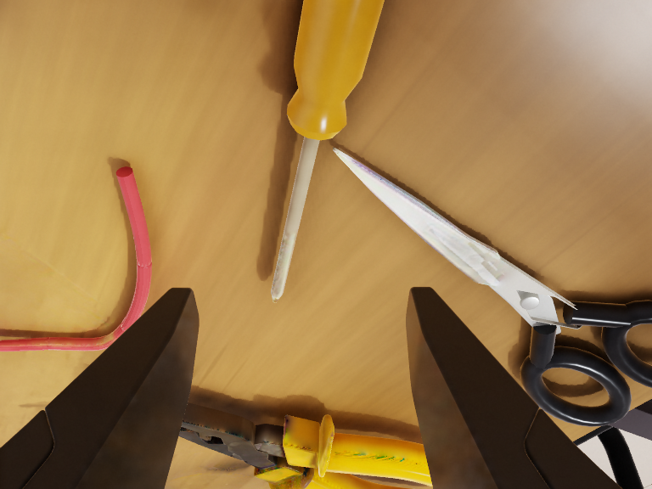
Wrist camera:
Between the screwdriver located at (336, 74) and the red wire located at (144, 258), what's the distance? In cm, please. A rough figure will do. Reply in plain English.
I get 9 centimeters.
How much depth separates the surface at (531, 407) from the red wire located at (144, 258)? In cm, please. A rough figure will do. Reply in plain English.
Something like 10 centimeters.
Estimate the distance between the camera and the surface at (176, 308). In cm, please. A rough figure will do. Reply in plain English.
About 11 centimeters from the camera.
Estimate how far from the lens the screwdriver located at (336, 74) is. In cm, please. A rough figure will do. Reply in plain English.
Looks like 13 centimeters.
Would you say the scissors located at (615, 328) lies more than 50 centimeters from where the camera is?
nope
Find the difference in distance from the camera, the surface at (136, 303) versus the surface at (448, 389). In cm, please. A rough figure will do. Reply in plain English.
11 centimeters.
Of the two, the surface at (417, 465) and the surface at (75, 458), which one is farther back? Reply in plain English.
The more distant is the surface at (417, 465).
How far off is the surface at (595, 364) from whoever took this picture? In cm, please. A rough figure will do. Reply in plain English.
22 centimeters, roughly.
